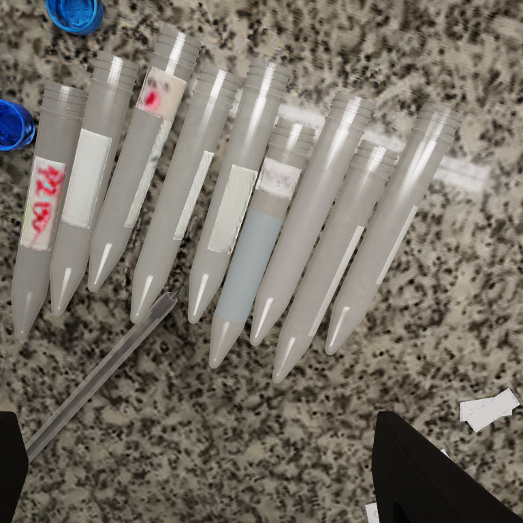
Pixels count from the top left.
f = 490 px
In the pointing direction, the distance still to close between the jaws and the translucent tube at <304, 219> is 0.13 metres.
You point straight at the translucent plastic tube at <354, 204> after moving 0.05 metres right and 0.00 metres up.
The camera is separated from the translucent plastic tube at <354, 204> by 0.21 metres.
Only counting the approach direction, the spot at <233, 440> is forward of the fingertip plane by 0.12 metres.
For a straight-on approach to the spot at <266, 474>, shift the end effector 0.01 metres right and 0.14 metres down.
